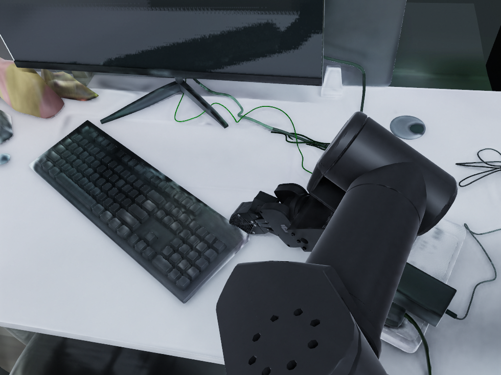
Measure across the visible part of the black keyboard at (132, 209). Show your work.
Actual span ≈ 14.8 cm
Edge pixels: (108, 237), (164, 174)
Apparent span = sqrt((164 - 108)^2 + (237 - 174)^2) = 84 px
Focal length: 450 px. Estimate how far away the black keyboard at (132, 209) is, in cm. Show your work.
Distance = focal length * actual span / apparent span = 450 * 14.8 / 84 = 79.3 cm
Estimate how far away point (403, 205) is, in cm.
38.4
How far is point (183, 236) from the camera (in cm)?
71.6
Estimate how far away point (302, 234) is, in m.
0.55
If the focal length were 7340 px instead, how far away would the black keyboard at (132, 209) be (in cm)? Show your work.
Distance = focal length * actual span / apparent span = 7340 * 14.8 / 84 = 1293.2 cm
